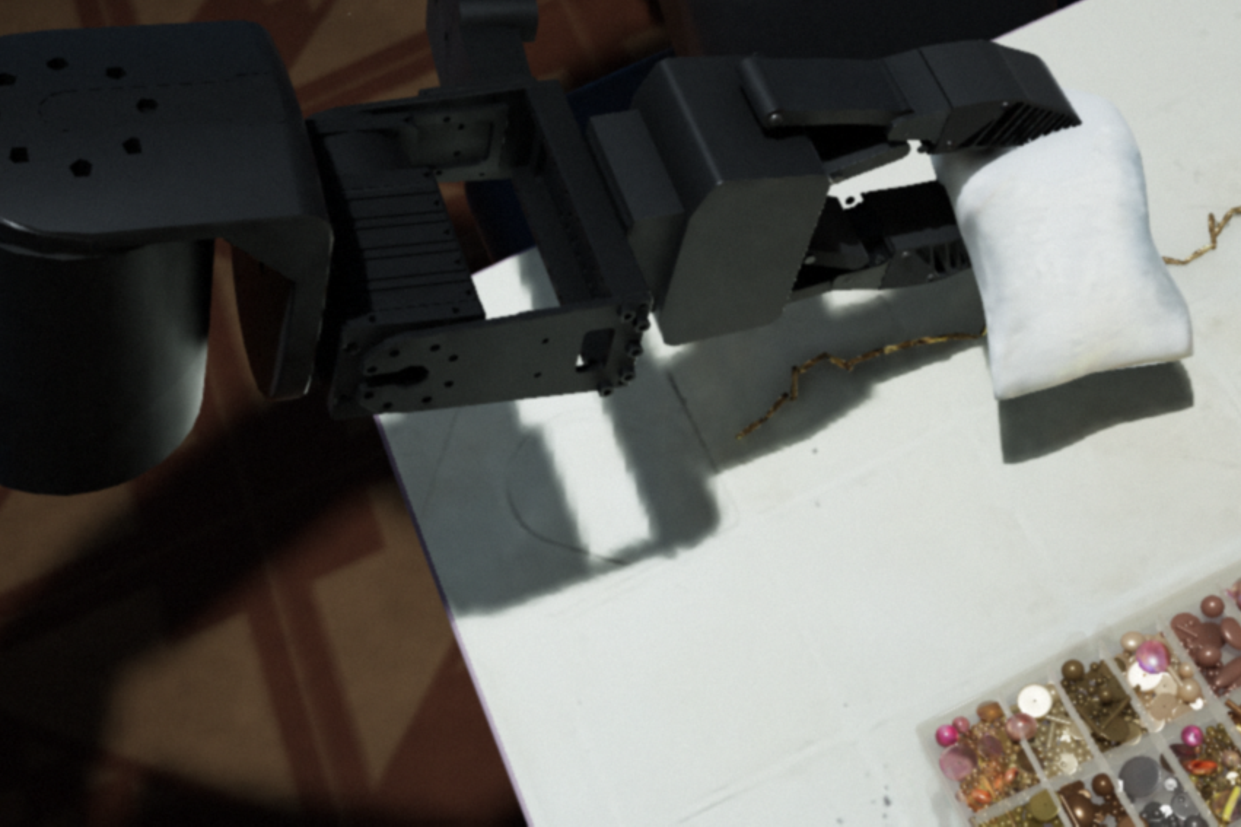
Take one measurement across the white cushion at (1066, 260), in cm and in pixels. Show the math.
Physical size ≈ 8.5 cm
Edges: (1034, 140), (1096, 371)
Apparent size = √((1096 - 1034)² + (371 - 140)²) = 239 px
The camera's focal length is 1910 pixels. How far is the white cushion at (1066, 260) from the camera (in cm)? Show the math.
Depth = focal length · physical size / apparent size = 1910 · 8.5 / 239 = 67.9 cm
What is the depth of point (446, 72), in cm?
65.3
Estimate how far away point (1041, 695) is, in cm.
64.9
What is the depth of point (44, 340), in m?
0.499
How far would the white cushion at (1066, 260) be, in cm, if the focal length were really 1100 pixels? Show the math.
Depth = focal length · physical size / apparent size = 1100 · 8.5 / 239 = 39.1 cm
